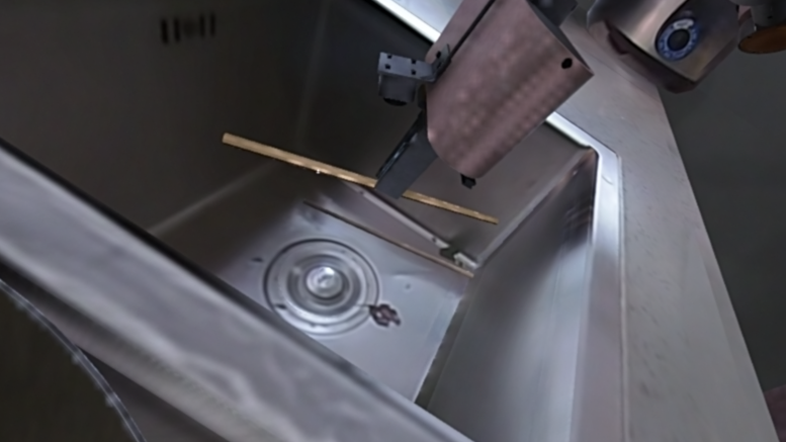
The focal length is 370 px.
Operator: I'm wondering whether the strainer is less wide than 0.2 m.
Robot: Yes.
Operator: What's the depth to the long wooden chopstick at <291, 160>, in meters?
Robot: The depth of the long wooden chopstick at <291, 160> is 0.280 m.
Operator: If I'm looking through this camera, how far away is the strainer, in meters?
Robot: From where the picture was taken, the strainer is about 0.359 m away.
